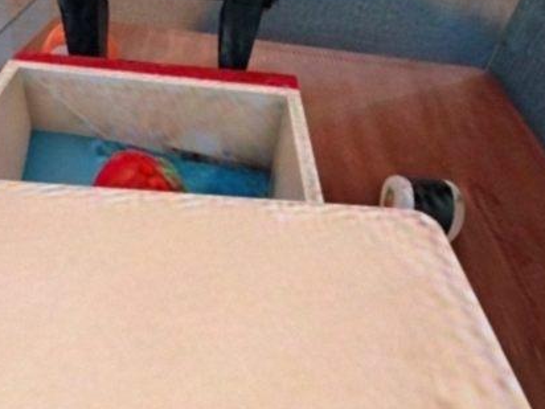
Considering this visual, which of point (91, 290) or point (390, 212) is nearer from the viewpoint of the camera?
point (91, 290)

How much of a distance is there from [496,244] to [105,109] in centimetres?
22.4

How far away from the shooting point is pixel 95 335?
8.0cm

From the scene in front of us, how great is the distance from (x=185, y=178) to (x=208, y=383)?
13.8 cm

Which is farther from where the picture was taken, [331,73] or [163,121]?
[331,73]

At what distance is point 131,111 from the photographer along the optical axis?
0.635 ft

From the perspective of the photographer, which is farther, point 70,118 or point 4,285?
point 70,118

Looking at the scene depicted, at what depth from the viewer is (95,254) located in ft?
0.30

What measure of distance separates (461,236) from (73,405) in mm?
255

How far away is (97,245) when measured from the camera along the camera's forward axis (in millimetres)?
95

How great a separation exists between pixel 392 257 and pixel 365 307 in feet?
0.06

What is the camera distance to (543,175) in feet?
1.14

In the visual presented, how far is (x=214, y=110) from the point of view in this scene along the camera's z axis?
0.20 metres

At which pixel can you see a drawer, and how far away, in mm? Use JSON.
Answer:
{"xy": [184, 126], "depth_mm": 200}

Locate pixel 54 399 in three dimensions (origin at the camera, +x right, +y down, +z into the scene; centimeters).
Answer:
(-3.4, 3.0, 7.0)

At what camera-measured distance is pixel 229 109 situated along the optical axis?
0.20m

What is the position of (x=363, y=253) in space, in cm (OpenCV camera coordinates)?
(1.9, 1.1, 10.7)

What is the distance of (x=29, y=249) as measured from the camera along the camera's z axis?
0.298 feet
